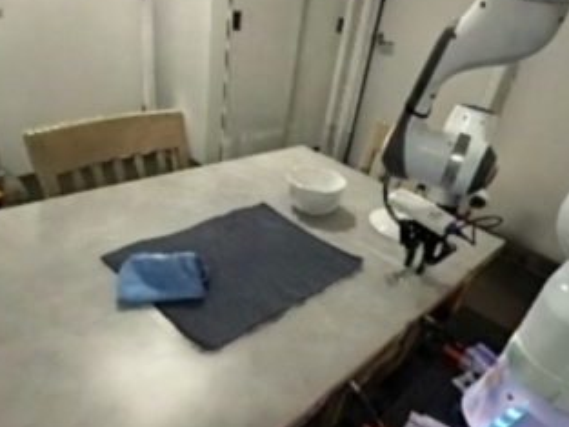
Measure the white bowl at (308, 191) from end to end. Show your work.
Actual span ≈ 13.7 cm
Edge pixels: (287, 190), (343, 190)
Apparent span = 343 − 287 = 56 px
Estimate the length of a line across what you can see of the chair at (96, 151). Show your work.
Actual span ≈ 41.9 cm
Edge pixels: (32, 165), (185, 134)
Apparent span = √((185 − 32)² + (165 − 134)²) = 156 px
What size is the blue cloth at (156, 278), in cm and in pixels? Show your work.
Actual span ≈ 15.4 cm
Edge pixels: (116, 278), (207, 278)
Apparent span = 207 − 116 = 91 px
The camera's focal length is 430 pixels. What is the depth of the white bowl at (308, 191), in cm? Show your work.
Distance = focal length × actual span / apparent span = 430 × 13.7 / 56 = 105.2 cm
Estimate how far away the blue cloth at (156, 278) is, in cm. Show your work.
Distance = focal length × actual span / apparent span = 430 × 15.4 / 91 = 72.8 cm
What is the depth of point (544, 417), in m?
0.499
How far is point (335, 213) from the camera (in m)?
1.124
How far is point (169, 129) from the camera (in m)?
1.206
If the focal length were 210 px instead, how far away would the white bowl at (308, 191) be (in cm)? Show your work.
Distance = focal length × actual span / apparent span = 210 × 13.7 / 56 = 51.4 cm
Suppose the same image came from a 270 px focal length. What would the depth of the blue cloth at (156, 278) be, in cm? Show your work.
Distance = focal length × actual span / apparent span = 270 × 15.4 / 91 = 45.7 cm
